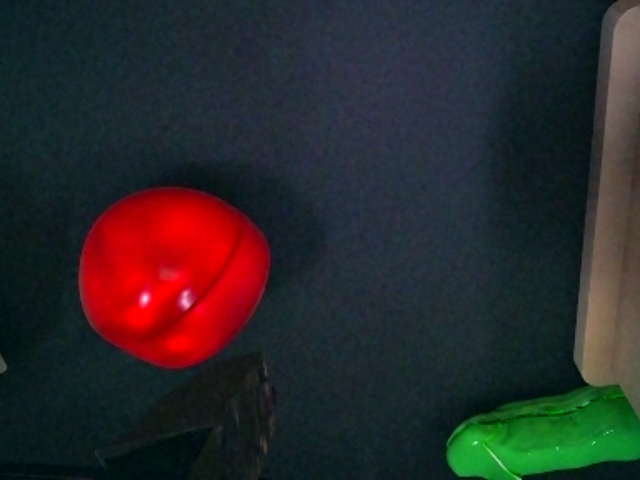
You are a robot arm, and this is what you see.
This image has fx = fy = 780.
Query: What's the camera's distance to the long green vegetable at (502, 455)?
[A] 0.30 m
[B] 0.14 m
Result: A
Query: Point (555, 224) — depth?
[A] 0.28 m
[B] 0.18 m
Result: A
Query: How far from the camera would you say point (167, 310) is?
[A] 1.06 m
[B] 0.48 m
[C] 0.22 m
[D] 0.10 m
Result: C
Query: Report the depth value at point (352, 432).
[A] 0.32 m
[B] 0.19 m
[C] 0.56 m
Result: A
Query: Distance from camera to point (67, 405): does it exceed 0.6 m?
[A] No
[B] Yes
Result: A
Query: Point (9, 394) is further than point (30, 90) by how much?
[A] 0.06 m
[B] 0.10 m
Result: A
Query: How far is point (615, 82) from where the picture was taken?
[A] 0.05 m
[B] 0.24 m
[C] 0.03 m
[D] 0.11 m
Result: B
